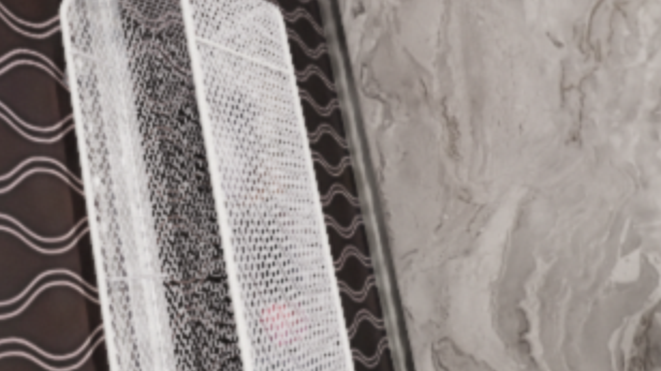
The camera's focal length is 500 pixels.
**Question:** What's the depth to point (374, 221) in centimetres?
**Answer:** 68.3cm

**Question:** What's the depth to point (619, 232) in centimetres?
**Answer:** 54.0cm

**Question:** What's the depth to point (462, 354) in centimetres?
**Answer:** 59.8cm

